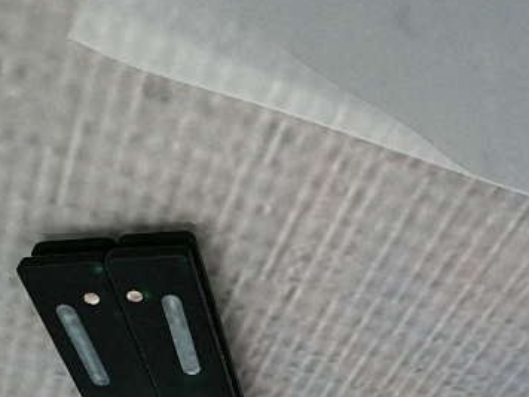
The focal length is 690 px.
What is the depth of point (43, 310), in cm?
25.1
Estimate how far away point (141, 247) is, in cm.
24.7
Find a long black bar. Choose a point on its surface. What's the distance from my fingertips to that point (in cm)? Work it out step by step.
Where the fingertips would meet: at (302, 321), depth ≈ 8.5 cm
Long black bar: at (118, 360), depth ≈ 26.8 cm
Forward = object depth − fingertip depth = 26.8 − 8.5 = 18.3 cm
Right of the fingertips ≈ -7.5 cm
Down from the fingertips ≈ 5.5 cm
Distance = √(forward² + right² + down²) = √(18.3² + (-7.5)² + 5.5²) = 20.5 cm
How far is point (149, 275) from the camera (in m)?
0.24
